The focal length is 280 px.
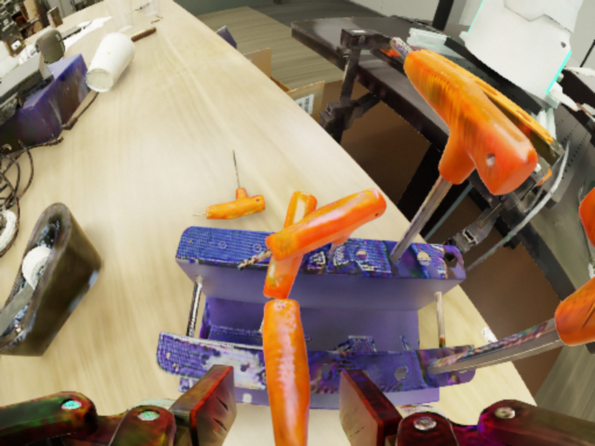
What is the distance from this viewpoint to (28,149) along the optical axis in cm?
30.9

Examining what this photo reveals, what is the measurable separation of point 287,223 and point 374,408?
9.1 cm

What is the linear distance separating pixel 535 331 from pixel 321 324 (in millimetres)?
174

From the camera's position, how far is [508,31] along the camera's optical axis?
0.214m

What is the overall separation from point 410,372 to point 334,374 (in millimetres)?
44

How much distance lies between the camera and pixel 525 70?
0.227 m

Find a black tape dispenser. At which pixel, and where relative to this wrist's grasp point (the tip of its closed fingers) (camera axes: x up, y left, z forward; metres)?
[64,283], offset (0.005, 0.203, 0.096)

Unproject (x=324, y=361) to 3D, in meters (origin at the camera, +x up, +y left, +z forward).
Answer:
(-0.074, -0.014, 0.135)

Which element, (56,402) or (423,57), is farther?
(423,57)

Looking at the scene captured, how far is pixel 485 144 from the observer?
0.232 feet

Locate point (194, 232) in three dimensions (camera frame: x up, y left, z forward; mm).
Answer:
(-6, 66, 170)

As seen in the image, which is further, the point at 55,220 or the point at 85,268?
the point at 85,268

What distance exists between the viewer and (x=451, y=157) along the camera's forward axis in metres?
0.091

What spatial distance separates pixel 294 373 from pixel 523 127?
29.8 cm

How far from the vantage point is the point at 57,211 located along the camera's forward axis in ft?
0.607

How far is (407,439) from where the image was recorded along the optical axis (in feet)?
0.125

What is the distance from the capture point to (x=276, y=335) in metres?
0.088

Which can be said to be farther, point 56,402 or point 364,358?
point 364,358
